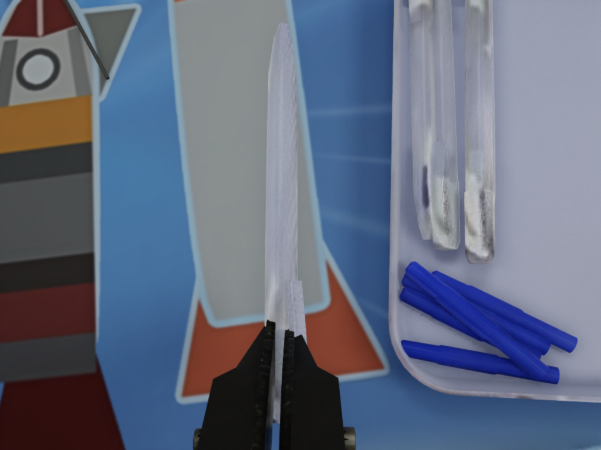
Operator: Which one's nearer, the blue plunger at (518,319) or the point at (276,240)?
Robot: point at (276,240)
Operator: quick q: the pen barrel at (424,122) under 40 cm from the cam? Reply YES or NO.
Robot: YES
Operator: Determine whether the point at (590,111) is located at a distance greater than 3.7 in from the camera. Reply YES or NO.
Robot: YES
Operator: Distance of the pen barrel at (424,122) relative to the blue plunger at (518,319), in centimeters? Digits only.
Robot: 8.1
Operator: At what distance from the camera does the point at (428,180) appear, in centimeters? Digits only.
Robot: 19.7
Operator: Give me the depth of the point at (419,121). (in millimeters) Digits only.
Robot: 203
